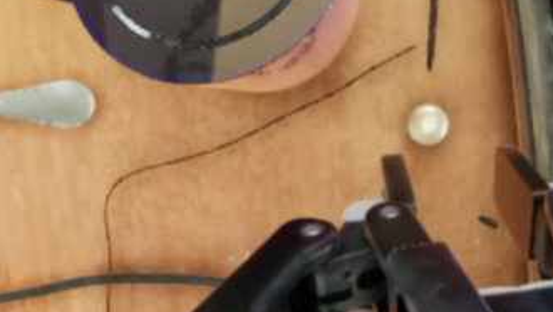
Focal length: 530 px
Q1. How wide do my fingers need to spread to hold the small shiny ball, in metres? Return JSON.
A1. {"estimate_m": 0.017}

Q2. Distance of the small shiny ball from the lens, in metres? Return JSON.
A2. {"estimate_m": 0.215}

